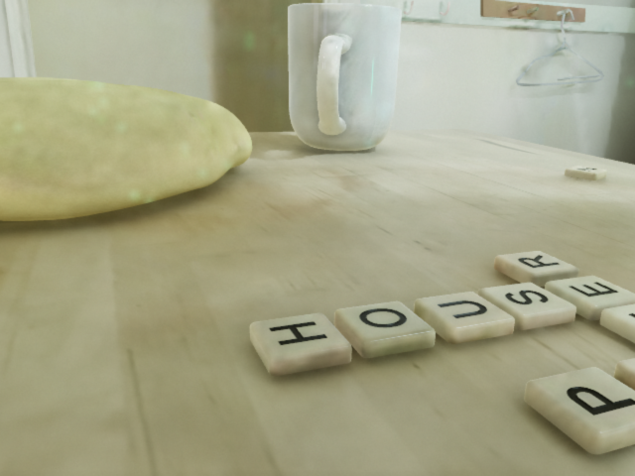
**Question:** How far would I have to move to get from the point at (364,40) to the point at (185,335) in a straight line?
A: 17.5 inches B: 11.6 inches
**Answer:** B

**Question:** Which would the camera see as farther away: the white mug near (335,97) or the point at (12,87)?
A: the white mug near (335,97) B: the point at (12,87)
**Answer:** A

**Question:** Please determine whether the point at (265,463) is closer to the camera than the point at (364,40).
A: Yes B: No
**Answer:** A

**Question:** distance from camera to the point at (424,344)?
A: 2.6 inches B: 1.3 inches C: 11.0 inches D: 5.4 inches
**Answer:** D

**Question:** Check whether the distance from the camera to the point at (423,394) is below 2 inches.
A: No B: Yes
**Answer:** A

**Question:** Judging by depth only, is the point at (185,335) nearer to the viewer than the point at (489,171)?
A: Yes B: No
**Answer:** A

